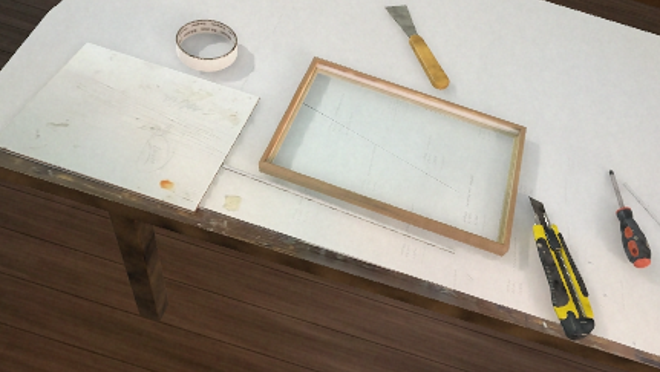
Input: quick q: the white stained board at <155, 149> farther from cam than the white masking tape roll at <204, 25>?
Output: No.
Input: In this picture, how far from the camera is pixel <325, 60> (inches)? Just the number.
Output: 32.5
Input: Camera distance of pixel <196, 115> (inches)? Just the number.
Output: 29.5
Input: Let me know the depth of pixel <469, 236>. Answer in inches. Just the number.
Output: 26.8
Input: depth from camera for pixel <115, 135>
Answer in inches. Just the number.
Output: 28.1
